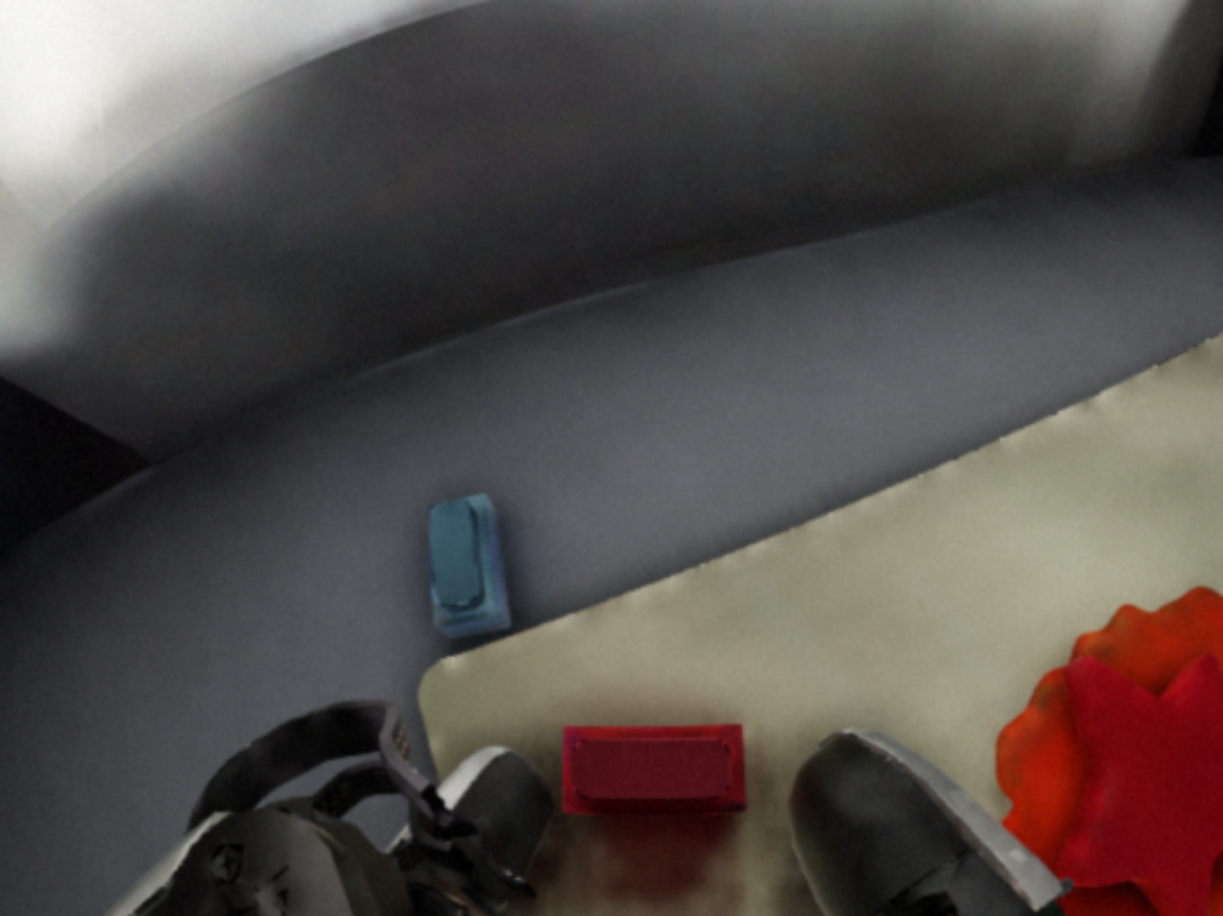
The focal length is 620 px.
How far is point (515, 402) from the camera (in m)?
0.17
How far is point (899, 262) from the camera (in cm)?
19.9
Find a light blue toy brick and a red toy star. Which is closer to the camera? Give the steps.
Light blue toy brick: pixel (459, 544), depth ≈ 13.6 cm
Red toy star: pixel (1138, 820), depth ≈ 9.0 cm
Compare the depths: 9.0 < 13.6
Closer to the camera: red toy star
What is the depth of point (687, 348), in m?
0.18
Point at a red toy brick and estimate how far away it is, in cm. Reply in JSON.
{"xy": [612, 756], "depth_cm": 9.6}
